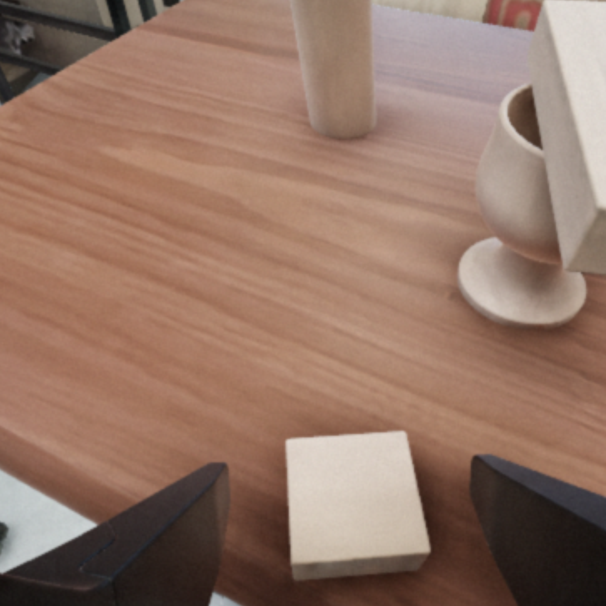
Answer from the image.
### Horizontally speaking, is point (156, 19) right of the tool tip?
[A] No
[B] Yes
A

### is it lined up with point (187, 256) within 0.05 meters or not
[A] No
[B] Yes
A

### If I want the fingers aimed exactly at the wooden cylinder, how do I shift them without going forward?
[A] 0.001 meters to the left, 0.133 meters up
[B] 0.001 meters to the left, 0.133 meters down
A

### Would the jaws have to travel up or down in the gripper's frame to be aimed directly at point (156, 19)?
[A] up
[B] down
A

